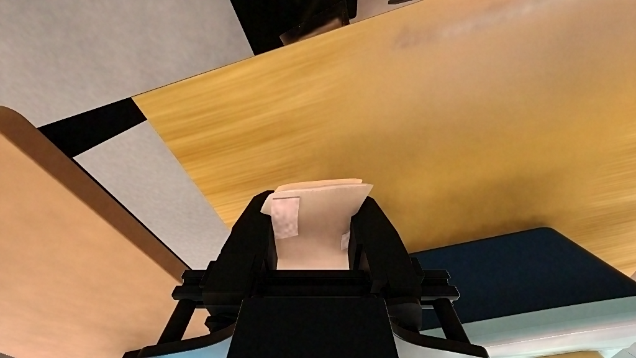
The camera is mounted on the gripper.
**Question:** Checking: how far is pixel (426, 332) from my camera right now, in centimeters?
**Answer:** 12.9 cm.

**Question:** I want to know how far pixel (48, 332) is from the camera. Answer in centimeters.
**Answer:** 31.7 cm or so.

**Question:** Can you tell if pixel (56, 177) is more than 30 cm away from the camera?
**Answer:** no

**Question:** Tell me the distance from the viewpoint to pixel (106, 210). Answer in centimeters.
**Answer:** Roughly 20.8 cm.

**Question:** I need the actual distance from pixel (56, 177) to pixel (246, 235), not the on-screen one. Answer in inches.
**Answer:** My estimate is 8.4 in.

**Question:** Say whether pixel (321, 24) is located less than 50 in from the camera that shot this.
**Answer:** yes

